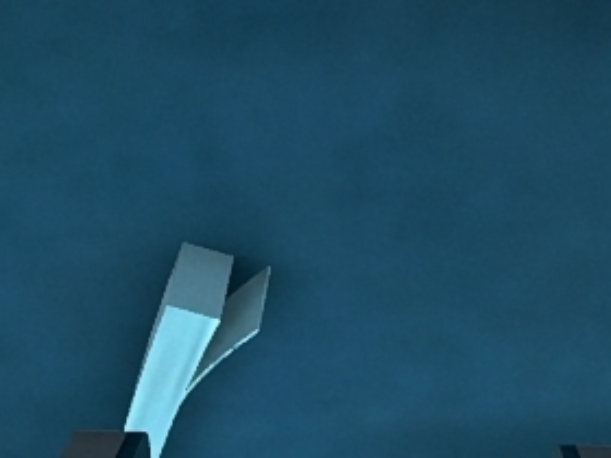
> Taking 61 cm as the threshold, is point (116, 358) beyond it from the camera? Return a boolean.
False
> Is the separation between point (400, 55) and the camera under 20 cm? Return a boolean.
False
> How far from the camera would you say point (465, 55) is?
27 cm
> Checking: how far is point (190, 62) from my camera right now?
27 cm
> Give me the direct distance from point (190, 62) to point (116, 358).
7 cm
